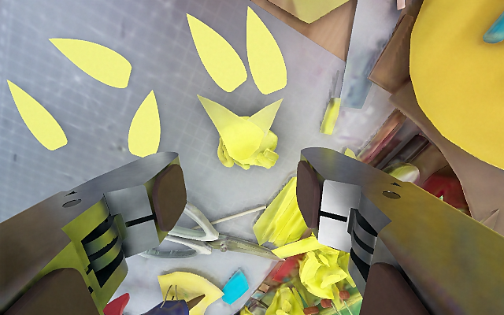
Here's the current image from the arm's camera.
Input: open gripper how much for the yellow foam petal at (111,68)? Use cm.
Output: 2.3 centimetres wide.
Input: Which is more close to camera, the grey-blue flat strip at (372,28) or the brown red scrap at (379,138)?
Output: The grey-blue flat strip sits closer.
